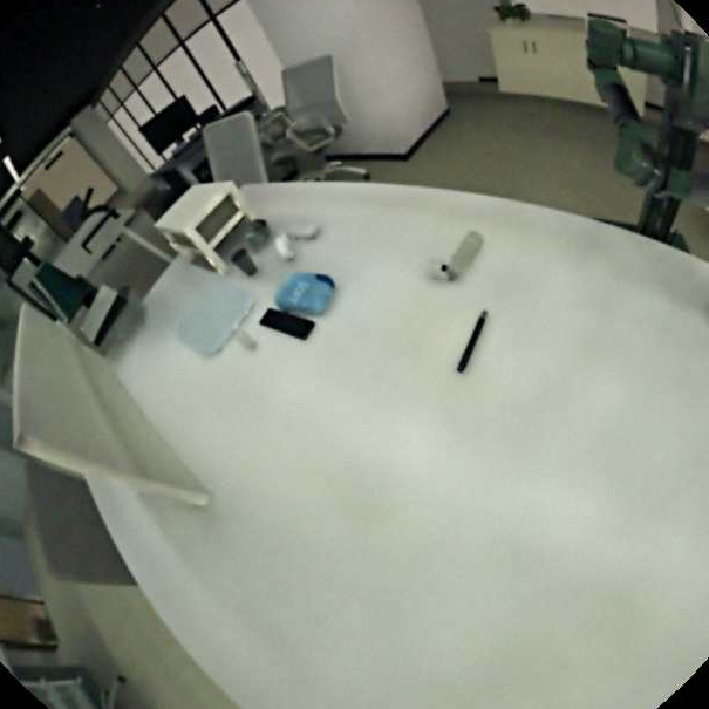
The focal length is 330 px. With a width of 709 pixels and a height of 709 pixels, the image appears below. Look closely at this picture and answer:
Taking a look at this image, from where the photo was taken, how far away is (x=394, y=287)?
636 millimetres

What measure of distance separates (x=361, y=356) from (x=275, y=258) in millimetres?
415

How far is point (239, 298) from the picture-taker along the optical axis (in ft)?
2.56

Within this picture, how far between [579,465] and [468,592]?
0.773 ft

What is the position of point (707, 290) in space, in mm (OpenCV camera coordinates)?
(719, -124, 371)

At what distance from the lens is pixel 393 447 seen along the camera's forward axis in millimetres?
487

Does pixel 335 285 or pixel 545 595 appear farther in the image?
pixel 335 285

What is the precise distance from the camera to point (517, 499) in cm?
38.5

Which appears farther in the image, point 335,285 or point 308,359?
point 335,285

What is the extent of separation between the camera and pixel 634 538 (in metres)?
0.28

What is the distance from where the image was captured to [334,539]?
0.44 m

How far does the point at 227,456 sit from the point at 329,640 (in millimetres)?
383

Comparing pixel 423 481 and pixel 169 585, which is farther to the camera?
pixel 169 585

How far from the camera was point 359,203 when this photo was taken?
0.82 m

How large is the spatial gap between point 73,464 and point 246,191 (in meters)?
1.15

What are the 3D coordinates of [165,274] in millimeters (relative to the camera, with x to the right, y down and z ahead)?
(-699, -292, 1042)

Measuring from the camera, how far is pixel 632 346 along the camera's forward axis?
1.341ft
